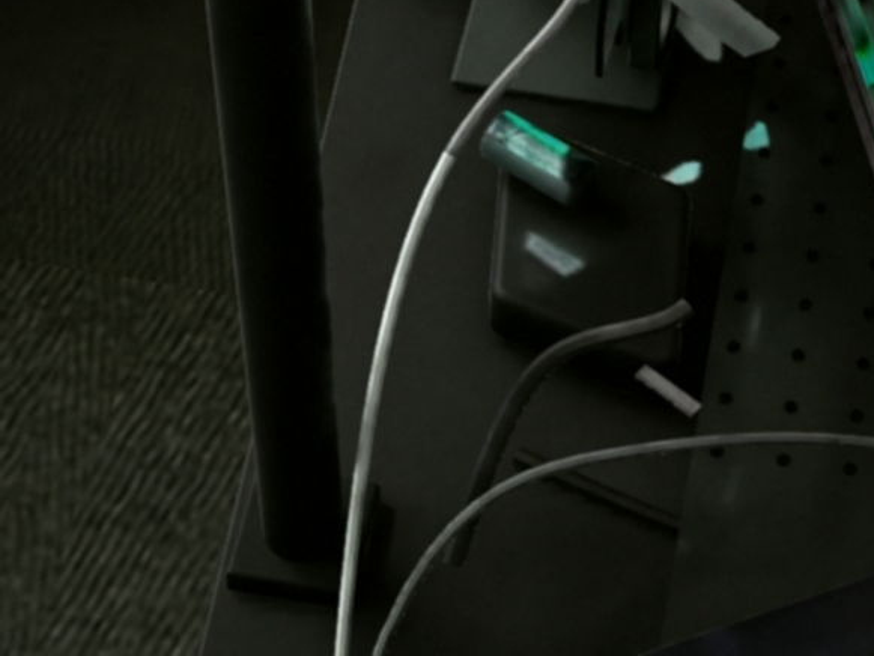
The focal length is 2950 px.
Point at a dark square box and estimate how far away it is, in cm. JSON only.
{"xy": [572, 265], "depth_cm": 120.0}
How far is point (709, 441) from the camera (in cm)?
106.1
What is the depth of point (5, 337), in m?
2.092
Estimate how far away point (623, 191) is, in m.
1.225
